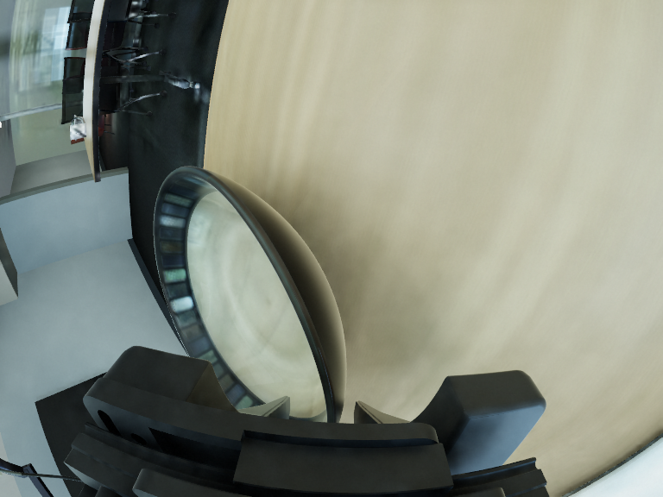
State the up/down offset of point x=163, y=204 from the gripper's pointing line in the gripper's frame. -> up: 3.7 inches
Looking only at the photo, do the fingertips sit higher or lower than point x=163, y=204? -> lower
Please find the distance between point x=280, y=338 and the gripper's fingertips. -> 2.9 inches
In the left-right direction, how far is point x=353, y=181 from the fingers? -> right: 0.6 inches
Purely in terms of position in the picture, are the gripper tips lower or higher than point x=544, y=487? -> higher
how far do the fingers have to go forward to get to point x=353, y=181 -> 1.8 inches
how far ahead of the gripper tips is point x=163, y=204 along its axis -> 3.1 inches
